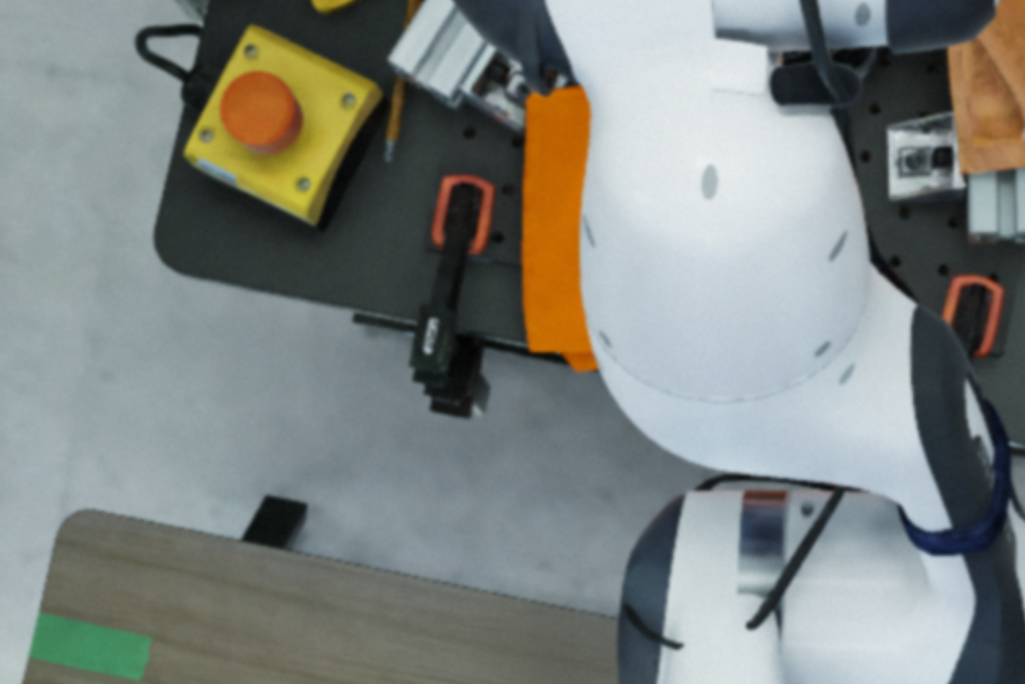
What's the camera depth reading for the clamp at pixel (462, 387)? 217 cm
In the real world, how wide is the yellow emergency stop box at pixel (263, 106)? 10 cm
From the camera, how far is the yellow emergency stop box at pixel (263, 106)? 204 cm
